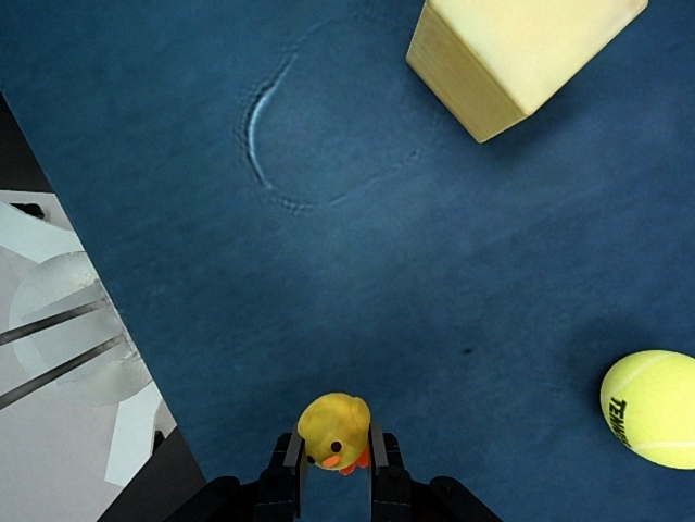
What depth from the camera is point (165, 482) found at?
0.43m

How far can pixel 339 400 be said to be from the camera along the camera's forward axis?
177 mm

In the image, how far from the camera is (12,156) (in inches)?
14.10

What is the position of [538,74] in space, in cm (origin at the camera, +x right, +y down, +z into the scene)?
(8.7, -8.5, 17.8)

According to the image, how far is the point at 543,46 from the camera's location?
6.95 inches

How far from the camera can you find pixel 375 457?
159 millimetres

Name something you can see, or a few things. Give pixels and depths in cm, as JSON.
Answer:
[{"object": "yellow rubber duck", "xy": [346, 431], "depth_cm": 16.8}]

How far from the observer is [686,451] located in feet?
0.68

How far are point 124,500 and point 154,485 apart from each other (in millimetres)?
32

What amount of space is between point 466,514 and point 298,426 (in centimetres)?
8.1

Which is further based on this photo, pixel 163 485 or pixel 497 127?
pixel 163 485

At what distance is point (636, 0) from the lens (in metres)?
0.17

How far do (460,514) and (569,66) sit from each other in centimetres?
18.9

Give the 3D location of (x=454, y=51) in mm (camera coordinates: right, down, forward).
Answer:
(52, -102, 190)

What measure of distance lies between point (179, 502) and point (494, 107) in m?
0.43

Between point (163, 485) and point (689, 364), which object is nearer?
point (689, 364)

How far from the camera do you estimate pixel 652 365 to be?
0.740ft

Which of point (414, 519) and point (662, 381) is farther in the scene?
point (662, 381)
